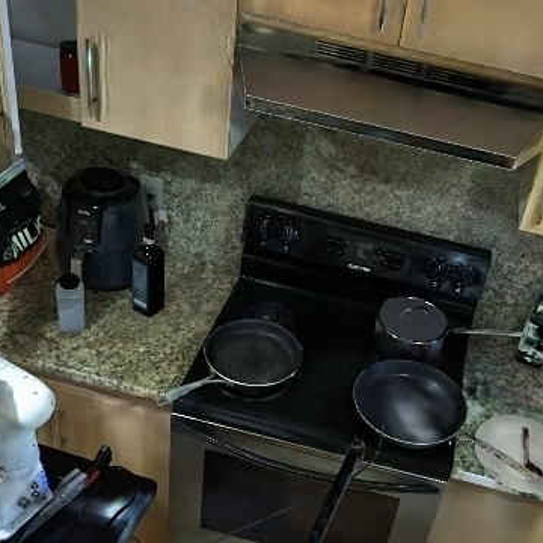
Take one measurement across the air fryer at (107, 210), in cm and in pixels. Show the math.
Real span ≈ 27.4 cm
Edges: (59, 200), (149, 219)
Span in pixels = √((149 − 59)² + (219 − 200)²) = 92 px
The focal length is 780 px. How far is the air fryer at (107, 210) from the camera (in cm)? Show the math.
Depth = focal length × real span ÷ span in pixels = 780 × 27.4 ÷ 92 = 232.3 cm
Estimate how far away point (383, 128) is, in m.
1.745
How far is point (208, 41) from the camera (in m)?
1.863
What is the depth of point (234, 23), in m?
1.826
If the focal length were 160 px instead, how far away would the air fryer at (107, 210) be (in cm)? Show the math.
Depth = focal length × real span ÷ span in pixels = 160 × 27.4 ÷ 92 = 47.7 cm
